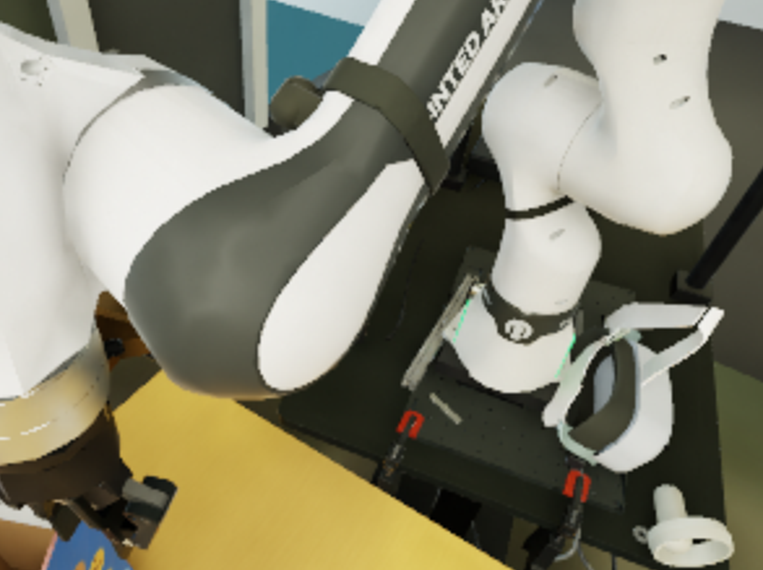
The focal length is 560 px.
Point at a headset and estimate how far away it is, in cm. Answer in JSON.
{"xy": [626, 417], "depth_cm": 67.9}
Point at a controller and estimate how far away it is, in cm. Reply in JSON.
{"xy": [673, 508], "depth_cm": 69.3}
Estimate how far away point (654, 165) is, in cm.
50.0
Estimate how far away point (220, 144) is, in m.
0.200
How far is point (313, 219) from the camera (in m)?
0.181
